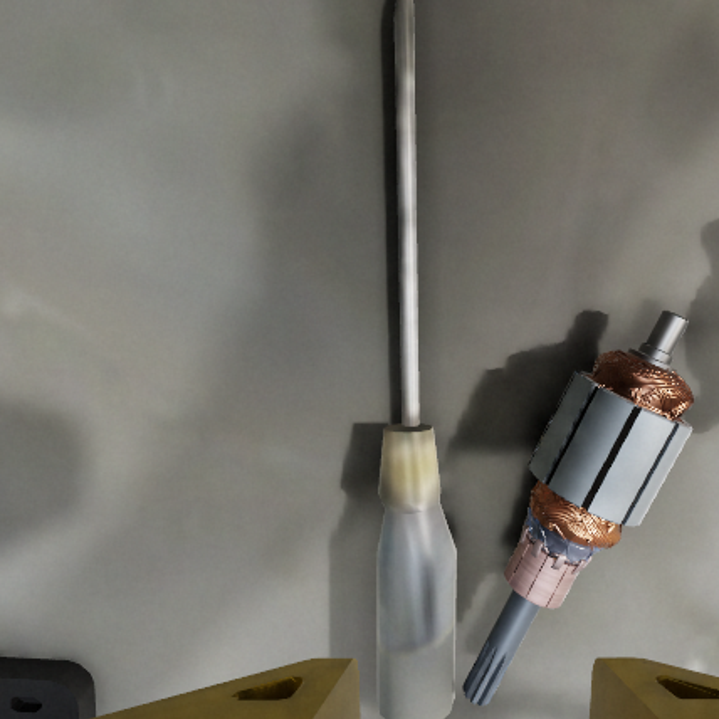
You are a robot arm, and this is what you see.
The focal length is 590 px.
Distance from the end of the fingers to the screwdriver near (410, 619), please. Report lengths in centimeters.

Approximately 11.8 cm

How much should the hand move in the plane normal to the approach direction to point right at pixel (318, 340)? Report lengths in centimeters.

4.5 cm left; 2.4 cm up

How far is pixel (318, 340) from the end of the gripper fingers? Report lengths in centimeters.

Approximately 13.6 cm

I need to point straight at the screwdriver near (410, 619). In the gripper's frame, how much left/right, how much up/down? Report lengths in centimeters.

1.5 cm left; 5.9 cm down

